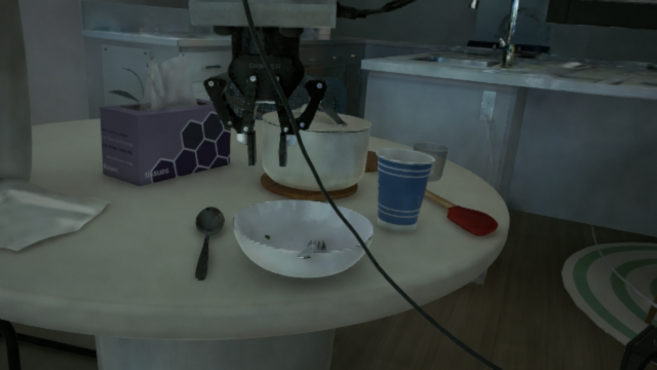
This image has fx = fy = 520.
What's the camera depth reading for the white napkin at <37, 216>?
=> Maybe 27.2 inches.
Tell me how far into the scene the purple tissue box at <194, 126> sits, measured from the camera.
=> Roughly 38.5 inches from the viewpoint.
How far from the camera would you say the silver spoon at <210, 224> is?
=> I'd say 29.4 inches.
